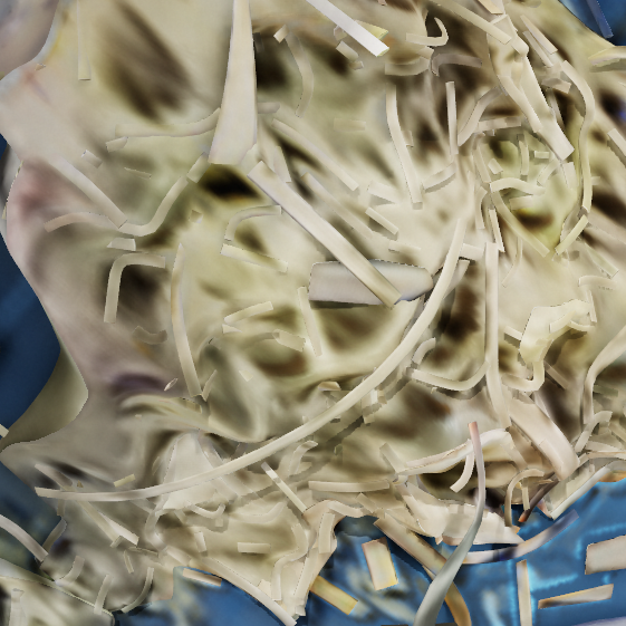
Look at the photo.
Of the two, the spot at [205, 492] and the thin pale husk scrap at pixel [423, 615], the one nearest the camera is the thin pale husk scrap at pixel [423, 615].
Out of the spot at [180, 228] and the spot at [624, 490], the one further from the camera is the spot at [624, 490].
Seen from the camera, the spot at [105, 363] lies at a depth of 23.9 cm.
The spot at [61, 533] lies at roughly 27.3 cm from the camera.
